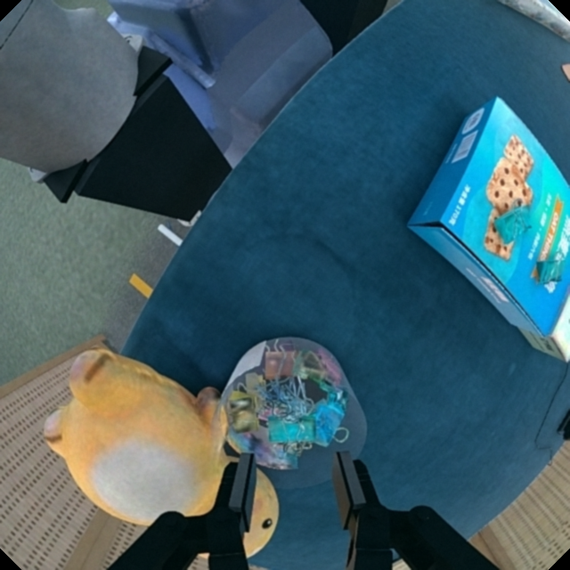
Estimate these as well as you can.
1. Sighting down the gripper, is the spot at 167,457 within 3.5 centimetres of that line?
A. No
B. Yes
A
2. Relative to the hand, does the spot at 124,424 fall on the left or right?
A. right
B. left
B
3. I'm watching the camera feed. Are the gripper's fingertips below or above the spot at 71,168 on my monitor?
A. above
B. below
B
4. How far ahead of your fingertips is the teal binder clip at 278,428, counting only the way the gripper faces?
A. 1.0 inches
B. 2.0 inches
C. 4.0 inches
B
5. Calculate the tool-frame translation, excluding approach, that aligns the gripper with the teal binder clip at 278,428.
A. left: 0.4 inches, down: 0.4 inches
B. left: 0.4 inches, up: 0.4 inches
A
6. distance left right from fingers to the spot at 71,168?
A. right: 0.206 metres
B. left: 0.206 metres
B
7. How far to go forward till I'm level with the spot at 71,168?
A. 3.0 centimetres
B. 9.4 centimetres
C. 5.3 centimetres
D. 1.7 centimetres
B
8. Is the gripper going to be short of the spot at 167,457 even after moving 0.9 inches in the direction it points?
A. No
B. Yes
A
